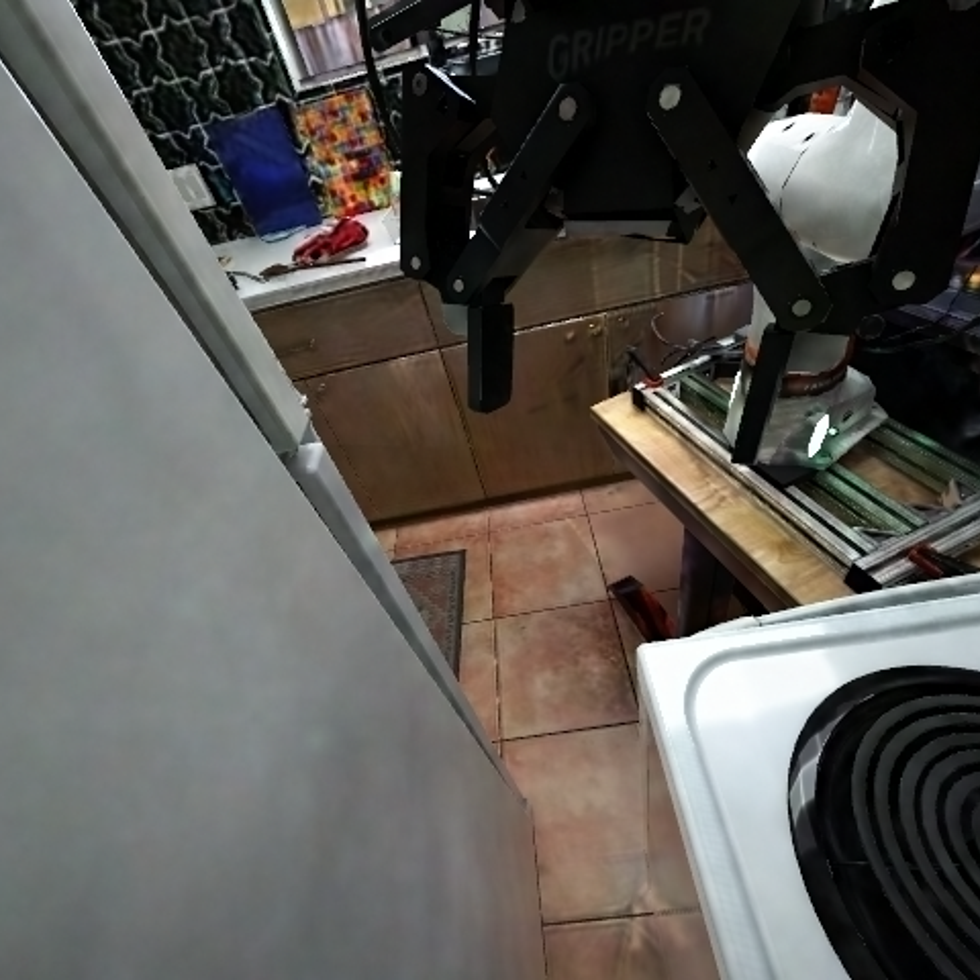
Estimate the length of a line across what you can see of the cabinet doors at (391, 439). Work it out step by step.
True size: about 40.3 cm
Endpoints: (345, 455), (460, 418)
Size in the image = sqrt((460 - 345)^2 + (455 - 418)^2) = 121 px
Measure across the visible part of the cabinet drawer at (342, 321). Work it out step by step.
True size: about 19.2 cm
Endpoints: (336, 294), (353, 365)
Size in the image = sqrt((353 - 336)^2 + (365 - 294)^2) = 73 px
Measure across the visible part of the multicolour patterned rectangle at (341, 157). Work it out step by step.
True size: about 22.9 cm
Endpoints: (316, 164), (385, 145)
Size in the image = sqrt((385 - 316)^2 + (164 - 145)^2) = 72 px
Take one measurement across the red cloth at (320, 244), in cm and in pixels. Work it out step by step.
True size: about 21.4 cm
Endpoints: (292, 259), (363, 224)
Size in the image = sqrt((363 - 292)^2 + (259 - 224)^2) = 79 px
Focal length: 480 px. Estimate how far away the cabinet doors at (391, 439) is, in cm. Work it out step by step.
Depth = focal length * true size / size in the image = 480 * 40.3 / 121 = 159.9 cm
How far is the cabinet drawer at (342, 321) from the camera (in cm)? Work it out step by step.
Depth = focal length * true size / size in the image = 480 * 19.2 / 73 = 126.2 cm
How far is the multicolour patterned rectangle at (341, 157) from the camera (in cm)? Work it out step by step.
Depth = focal length * true size / size in the image = 480 * 22.9 / 72 = 152.7 cm
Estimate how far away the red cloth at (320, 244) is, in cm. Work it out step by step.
Depth = focal length * true size / size in the image = 480 * 21.4 / 79 = 130.0 cm
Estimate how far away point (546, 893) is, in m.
0.987
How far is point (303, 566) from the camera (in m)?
0.323
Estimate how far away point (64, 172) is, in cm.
19.9
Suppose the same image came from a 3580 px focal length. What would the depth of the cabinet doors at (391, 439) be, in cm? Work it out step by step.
Depth = focal length * true size / size in the image = 3580 * 40.3 / 121 = 1192.3 cm
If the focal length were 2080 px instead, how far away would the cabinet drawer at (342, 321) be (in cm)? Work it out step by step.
Depth = focal length * true size / size in the image = 2080 * 19.2 / 73 = 547.1 cm
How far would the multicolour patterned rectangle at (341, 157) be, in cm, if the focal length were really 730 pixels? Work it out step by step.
Depth = focal length * true size / size in the image = 730 * 22.9 / 72 = 232.2 cm
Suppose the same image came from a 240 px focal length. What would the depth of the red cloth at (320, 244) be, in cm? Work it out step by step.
Depth = focal length * true size / size in the image = 240 * 21.4 / 79 = 65.0 cm
